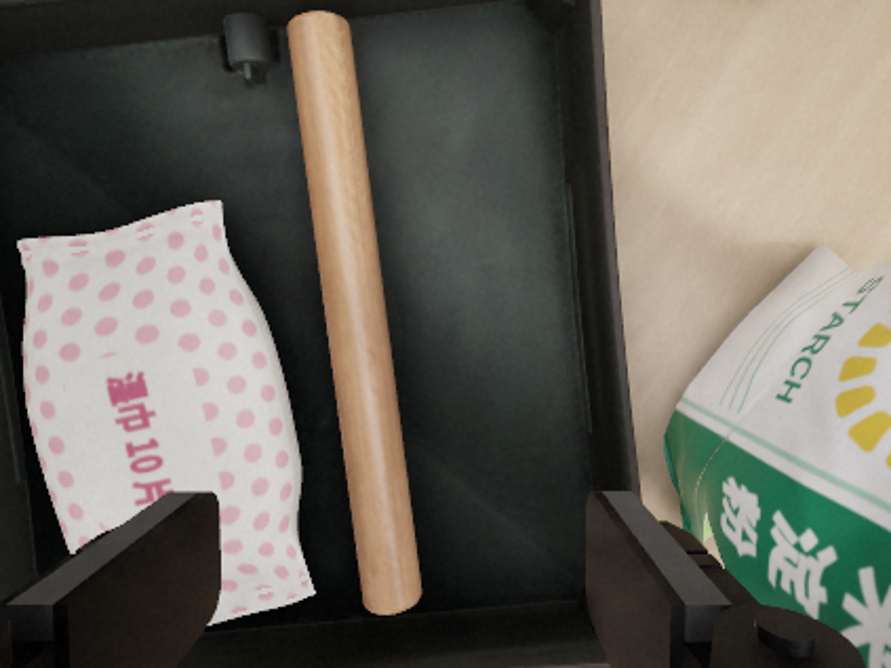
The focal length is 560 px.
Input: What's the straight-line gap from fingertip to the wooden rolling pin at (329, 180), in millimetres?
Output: roughly 158 mm
